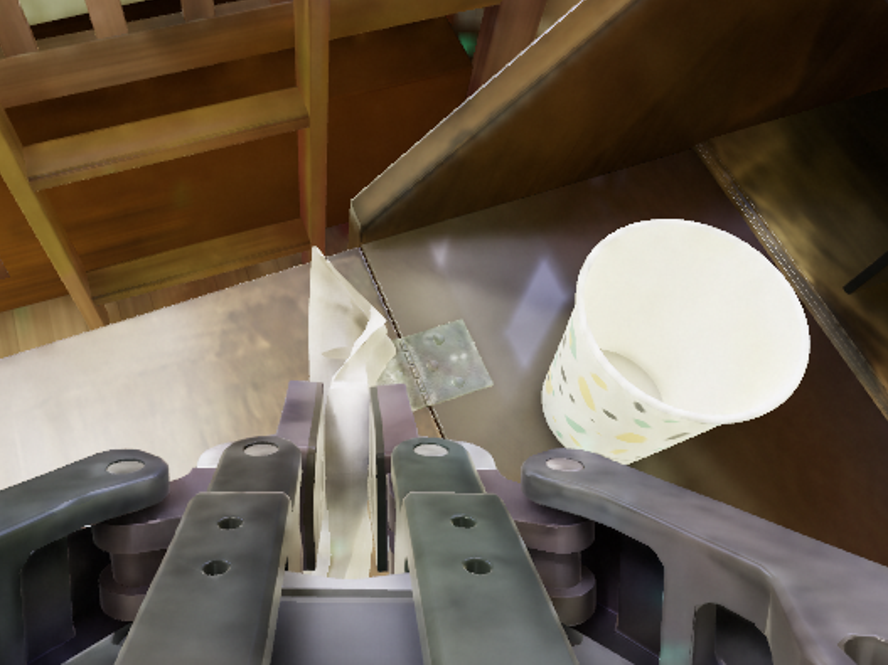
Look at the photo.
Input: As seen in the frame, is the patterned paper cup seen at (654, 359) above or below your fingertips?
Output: In the frame, the patterned paper cup seen at (654, 359) is above the fingertips.
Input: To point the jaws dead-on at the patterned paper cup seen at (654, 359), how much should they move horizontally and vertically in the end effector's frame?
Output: It's 15.5 cm right and 4.7 cm down.
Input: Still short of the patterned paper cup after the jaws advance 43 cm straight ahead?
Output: No
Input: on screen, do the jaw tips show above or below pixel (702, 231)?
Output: In the image, the jaw tips are below pixel (702, 231).
